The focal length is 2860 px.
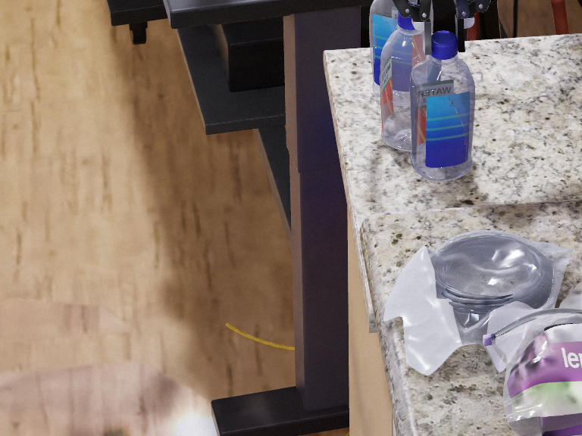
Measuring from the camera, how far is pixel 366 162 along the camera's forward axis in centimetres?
322.8

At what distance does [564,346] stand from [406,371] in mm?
168

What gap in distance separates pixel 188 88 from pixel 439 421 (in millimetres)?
2170

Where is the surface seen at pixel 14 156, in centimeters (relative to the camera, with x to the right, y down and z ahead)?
(-45.3, -10.1, 467.6)

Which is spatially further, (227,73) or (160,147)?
(160,147)

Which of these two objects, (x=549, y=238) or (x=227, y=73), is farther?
(x=227, y=73)

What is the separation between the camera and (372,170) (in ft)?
10.550

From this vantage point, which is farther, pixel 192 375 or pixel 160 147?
pixel 160 147

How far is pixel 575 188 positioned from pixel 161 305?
4.278 feet

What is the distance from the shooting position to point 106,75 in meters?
4.852

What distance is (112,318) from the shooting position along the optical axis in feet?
14.258

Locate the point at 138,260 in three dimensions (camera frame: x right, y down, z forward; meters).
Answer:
(-0.238, 0.066, 4.456)

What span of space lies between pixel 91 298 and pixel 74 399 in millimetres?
232

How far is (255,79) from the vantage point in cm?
433.0

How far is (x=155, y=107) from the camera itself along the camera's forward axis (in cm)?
477.6

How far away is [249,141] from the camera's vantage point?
4.694 meters

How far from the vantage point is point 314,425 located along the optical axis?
401.4 centimetres

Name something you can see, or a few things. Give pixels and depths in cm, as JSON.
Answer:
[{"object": "water bottle", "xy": [447, 154], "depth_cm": 312.3}, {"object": "clear plastic packaging", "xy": [495, 265], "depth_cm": 285.9}]
